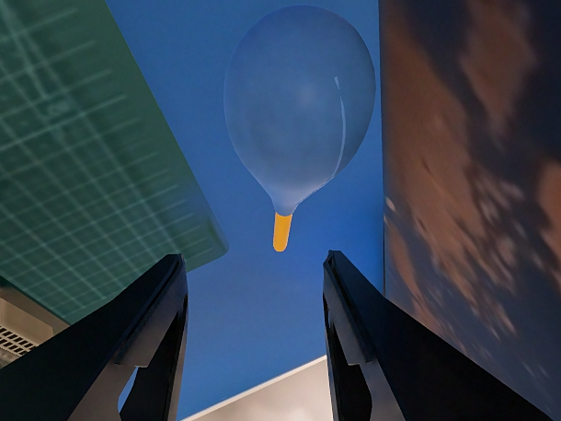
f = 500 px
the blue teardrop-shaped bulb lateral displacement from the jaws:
right 1.2 centimeters
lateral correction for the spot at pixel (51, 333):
left 9.1 centimeters
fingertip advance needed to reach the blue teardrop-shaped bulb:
1.7 centimeters
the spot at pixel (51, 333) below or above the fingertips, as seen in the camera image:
below
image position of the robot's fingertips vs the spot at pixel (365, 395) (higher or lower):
higher
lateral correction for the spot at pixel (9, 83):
left
